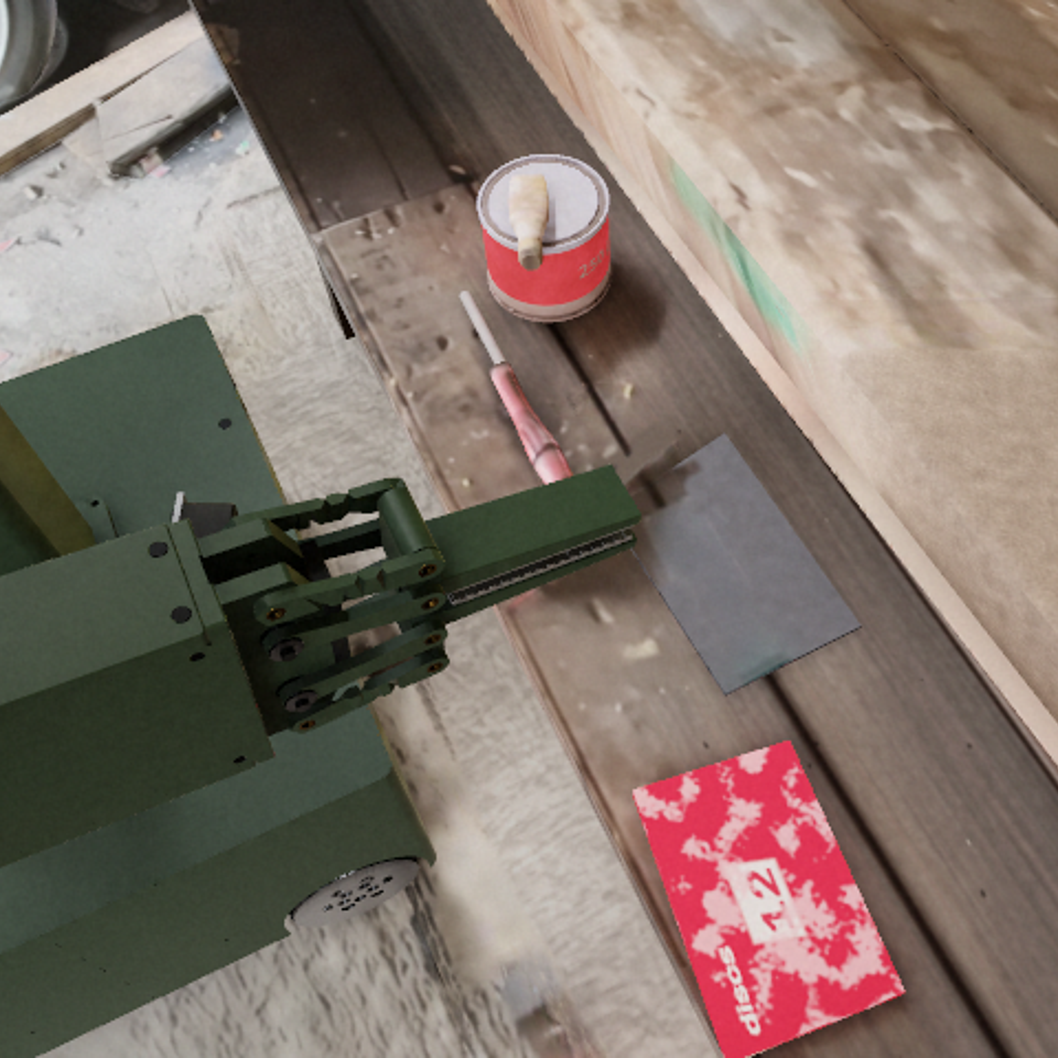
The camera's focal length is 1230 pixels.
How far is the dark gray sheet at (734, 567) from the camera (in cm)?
69.0
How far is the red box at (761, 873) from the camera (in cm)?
54.3
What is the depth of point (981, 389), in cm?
48.6
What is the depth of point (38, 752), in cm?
34.2
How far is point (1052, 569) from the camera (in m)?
0.441
